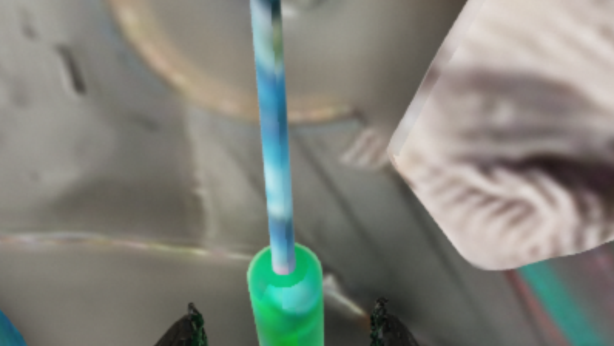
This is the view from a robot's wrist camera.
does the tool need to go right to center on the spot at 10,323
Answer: no
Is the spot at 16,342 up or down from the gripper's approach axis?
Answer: down
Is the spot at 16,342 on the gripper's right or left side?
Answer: left
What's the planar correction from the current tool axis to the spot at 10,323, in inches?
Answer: 3.1 in to the left, 0.8 in down
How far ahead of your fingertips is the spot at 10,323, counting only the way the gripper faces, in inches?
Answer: 0.8 in
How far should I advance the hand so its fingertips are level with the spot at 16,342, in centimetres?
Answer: 2.0 cm
